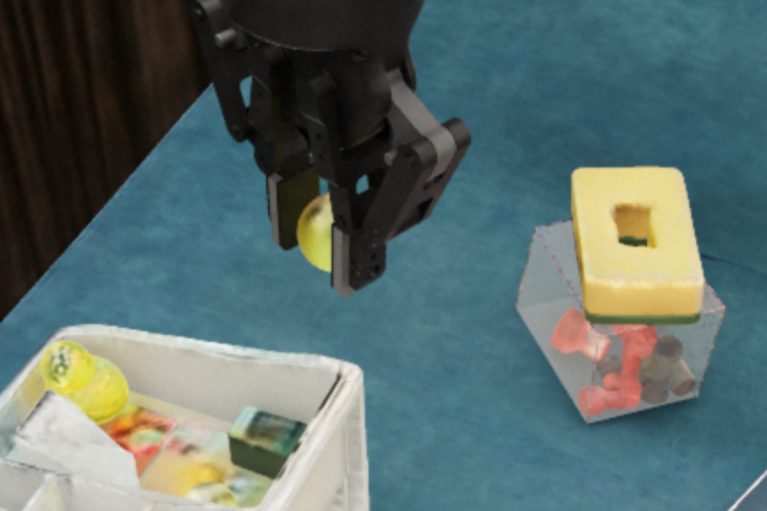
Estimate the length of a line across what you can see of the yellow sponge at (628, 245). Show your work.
Physical size ≈ 7.2 cm
Edge pixels: (575, 245), (696, 245)
Size in the image = 696 − 575 = 121 px
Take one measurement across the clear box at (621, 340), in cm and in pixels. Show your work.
Physical size ≈ 13.6 cm
Edge pixels: (518, 294), (703, 377)
Size in the image = √((703 − 518)² + (377 − 294)²) = 203 px
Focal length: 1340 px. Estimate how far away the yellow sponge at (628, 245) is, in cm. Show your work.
Distance from the camera = focal length × physical size ÷ size in the image = 1340 × 7.2 ÷ 121 = 79.7 cm
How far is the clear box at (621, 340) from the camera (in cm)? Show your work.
Distance from the camera = focal length × physical size ÷ size in the image = 1340 × 13.6 ÷ 203 = 89.8 cm
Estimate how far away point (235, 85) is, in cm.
53.3
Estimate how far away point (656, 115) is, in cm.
107.0
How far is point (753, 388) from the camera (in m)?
0.877
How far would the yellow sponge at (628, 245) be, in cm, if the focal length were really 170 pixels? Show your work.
Distance from the camera = focal length × physical size ÷ size in the image = 170 × 7.2 ÷ 121 = 10.1 cm
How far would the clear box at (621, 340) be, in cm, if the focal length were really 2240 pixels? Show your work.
Distance from the camera = focal length × physical size ÷ size in the image = 2240 × 13.6 ÷ 203 = 150.1 cm
